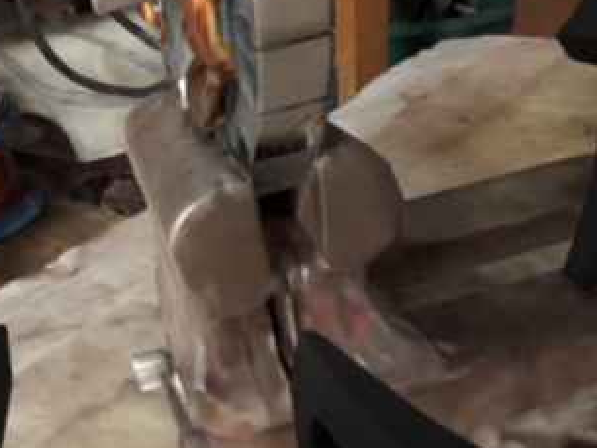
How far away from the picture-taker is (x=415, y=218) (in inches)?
12.50

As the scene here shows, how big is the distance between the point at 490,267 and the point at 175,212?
167 millimetres

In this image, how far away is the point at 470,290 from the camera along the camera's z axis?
286 mm

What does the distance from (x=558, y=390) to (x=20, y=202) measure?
0.529 metres

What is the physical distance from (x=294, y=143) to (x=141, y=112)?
3.98 inches

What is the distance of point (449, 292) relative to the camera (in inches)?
11.16

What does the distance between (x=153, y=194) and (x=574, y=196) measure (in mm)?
212

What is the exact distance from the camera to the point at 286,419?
0.209 metres

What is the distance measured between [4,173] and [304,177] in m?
0.514

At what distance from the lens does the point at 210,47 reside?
158mm

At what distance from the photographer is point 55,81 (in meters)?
0.608

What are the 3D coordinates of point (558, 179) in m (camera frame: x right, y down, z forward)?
(0.120, -0.023, 0.339)

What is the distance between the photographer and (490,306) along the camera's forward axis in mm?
257

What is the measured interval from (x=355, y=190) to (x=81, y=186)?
629mm

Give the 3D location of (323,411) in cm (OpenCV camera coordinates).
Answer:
(0.3, 2.8, 9.9)

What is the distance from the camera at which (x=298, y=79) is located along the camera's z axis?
0.149 metres

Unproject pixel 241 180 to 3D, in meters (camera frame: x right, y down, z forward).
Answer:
(-0.016, -0.012, 0.170)

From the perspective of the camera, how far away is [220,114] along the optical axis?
0.179m
